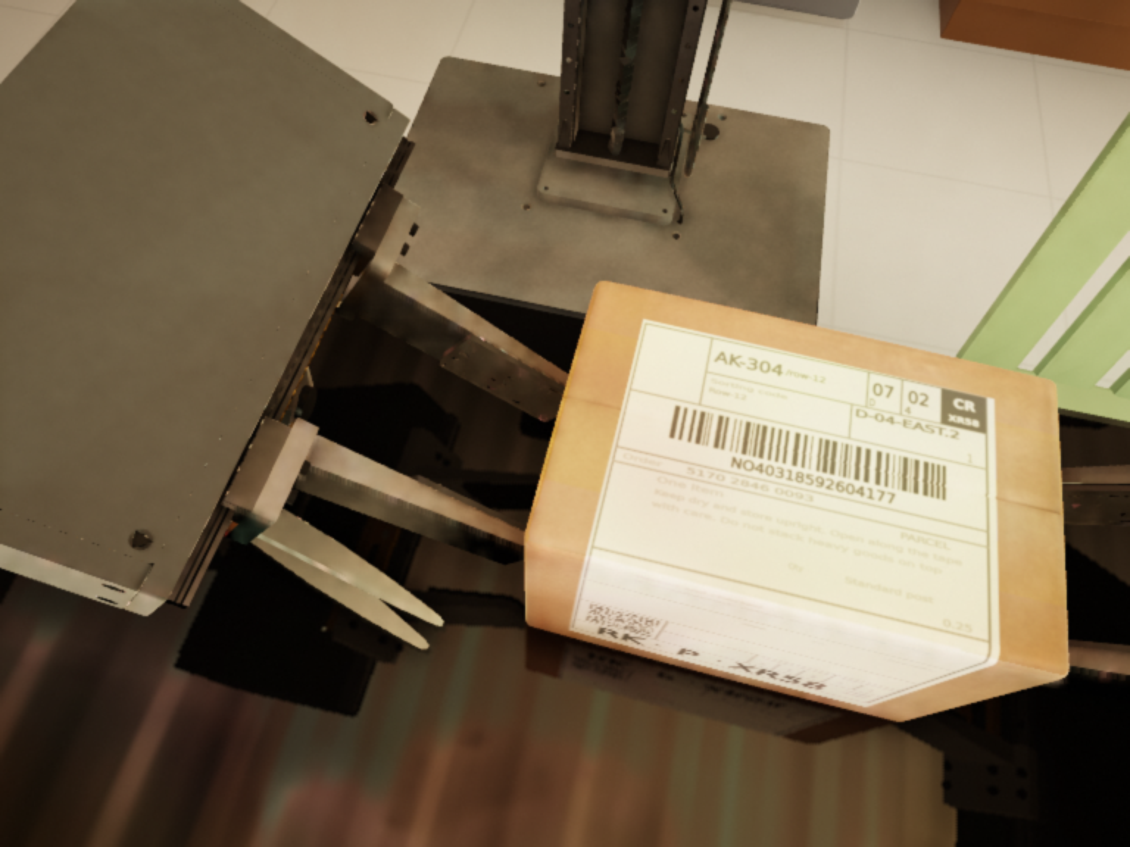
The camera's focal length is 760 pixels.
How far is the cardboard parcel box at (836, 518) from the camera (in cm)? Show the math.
True span ≈ 13.4 cm
Opposite edges: (547, 452), (1064, 571)
Span in the image = √((1064 − 547)² + (571 − 452)²) = 531 px
Distance = focal length × true span ÷ span in the image = 760 × 13.4 ÷ 531 = 19.2 cm
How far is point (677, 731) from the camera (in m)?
0.254
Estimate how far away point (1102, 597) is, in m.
0.282
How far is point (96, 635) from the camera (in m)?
0.260
